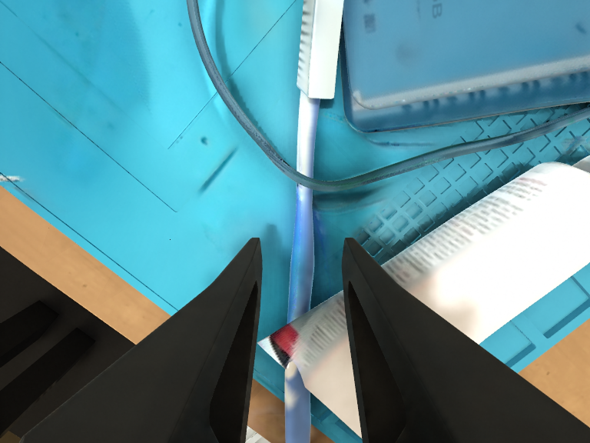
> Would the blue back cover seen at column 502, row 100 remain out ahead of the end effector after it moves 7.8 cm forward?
no
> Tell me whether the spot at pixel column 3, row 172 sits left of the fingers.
yes
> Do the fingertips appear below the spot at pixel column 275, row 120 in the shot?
yes
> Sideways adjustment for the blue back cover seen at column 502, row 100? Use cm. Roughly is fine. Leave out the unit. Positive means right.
7
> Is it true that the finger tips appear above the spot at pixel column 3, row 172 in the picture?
no
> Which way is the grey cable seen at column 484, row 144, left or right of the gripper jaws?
right
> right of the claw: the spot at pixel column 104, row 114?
no
